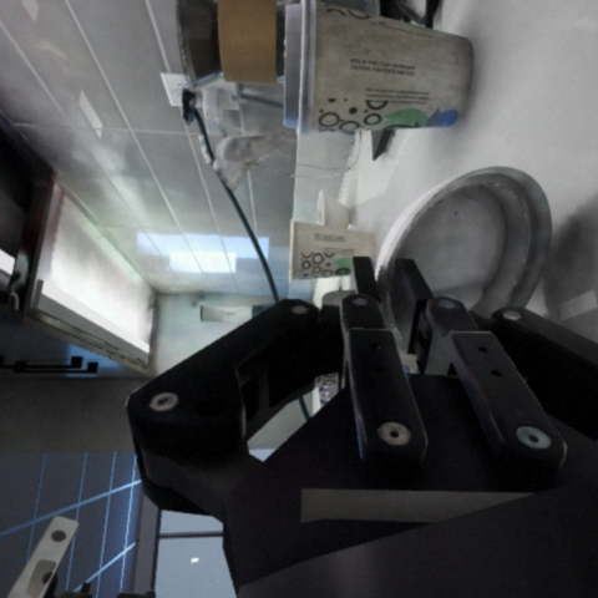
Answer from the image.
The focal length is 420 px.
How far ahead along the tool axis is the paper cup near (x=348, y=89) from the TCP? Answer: Looks like 14.8 centimetres.
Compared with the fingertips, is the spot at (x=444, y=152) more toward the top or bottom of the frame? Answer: The spot at (x=444, y=152) is nearer the top of the frame than the fingertips.
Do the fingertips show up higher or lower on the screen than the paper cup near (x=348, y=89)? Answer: The fingertips are lower in the frame.
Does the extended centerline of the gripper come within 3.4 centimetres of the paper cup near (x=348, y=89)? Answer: No.
